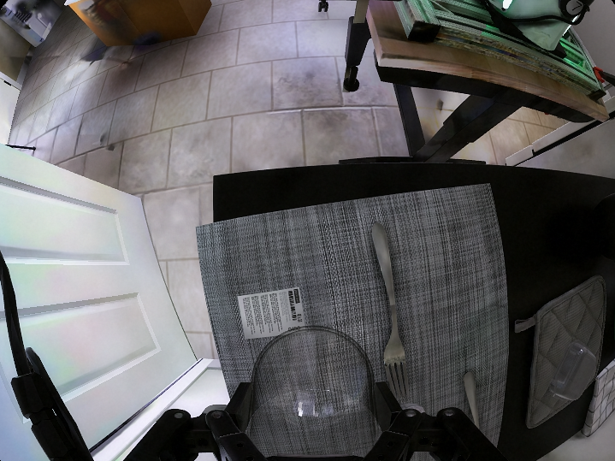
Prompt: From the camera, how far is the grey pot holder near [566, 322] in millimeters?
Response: Roughly 223 millimetres.

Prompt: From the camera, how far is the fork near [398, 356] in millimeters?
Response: Roughly 236 millimetres.

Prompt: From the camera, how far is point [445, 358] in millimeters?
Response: Roughly 237 millimetres.

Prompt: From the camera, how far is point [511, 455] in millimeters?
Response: Roughly 212 millimetres.

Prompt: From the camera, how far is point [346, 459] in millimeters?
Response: Roughly 73 millimetres.

